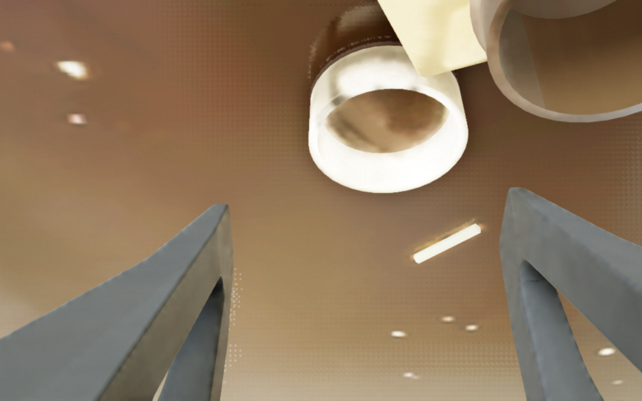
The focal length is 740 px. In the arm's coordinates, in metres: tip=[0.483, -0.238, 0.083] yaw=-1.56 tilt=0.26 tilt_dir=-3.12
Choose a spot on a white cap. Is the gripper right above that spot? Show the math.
White cap: pixel (406, 122)
Spot straight below the gripper: (359, 86)
Gap right in the picture: about 0.012 m
Gap up in the picture: about -0.011 m
Picture right, in the arm's axes = (cos(yaw), sin(yaw)) = (cos(-1.56), sin(-1.56)) = (0.011, -1.000)
Picture up, in the arm's axes = (-sin(yaw), cos(yaw)) = (1.000, 0.011)
Move = gap right * picture right + gap up * picture up = 0.012 * (0.011, -1.000) + (-0.011) * (1.000, 0.011) = (-0.011, -0.012) m
Target = tip + move = (0.483, -0.238) + (-0.011, -0.012) = (0.472, -0.250) m
Distance to move = sqrt((-0.011)^2 + (-0.012)^2) = 0.016 m
Lined up (within 0.02 m)? 0.016 < 0.02, so yes
